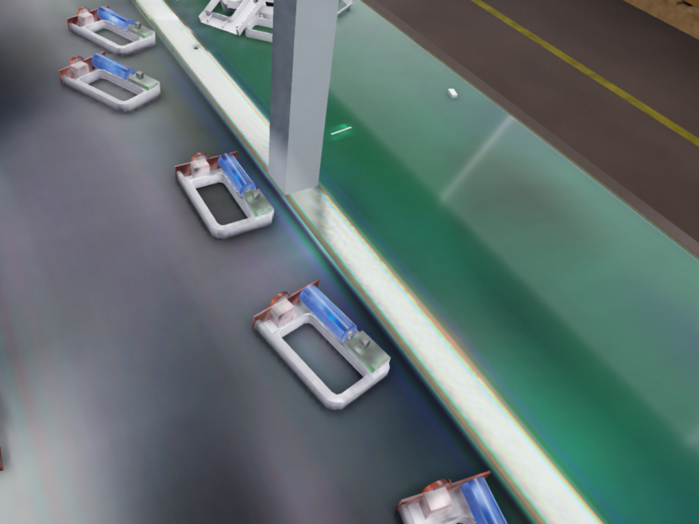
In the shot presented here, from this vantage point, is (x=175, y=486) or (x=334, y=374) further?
(x=334, y=374)

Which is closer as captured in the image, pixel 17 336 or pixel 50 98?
pixel 17 336

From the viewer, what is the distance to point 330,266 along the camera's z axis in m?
0.503

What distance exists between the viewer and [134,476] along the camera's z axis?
35.5cm

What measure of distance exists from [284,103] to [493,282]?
0.821ft

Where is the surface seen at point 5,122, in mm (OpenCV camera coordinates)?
(-363, -147, 584)

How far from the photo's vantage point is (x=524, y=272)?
52.6cm

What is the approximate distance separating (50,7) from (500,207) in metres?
0.671

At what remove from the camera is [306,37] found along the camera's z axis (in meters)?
0.447

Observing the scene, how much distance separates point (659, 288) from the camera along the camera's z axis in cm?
53.5

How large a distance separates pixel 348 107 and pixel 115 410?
452mm

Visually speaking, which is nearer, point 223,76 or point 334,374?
point 334,374

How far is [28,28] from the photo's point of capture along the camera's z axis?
2.370 feet

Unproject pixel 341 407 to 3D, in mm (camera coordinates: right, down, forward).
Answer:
(-6, 106, 403)

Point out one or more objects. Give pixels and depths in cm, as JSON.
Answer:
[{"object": "white conveyor rail", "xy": [515, 464], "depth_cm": 39.1}, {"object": "white blue assembly", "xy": [247, 195], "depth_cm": 53.1}]

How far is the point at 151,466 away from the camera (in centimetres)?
36.1

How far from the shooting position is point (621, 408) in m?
0.436

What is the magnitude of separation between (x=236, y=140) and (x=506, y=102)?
190.9 cm
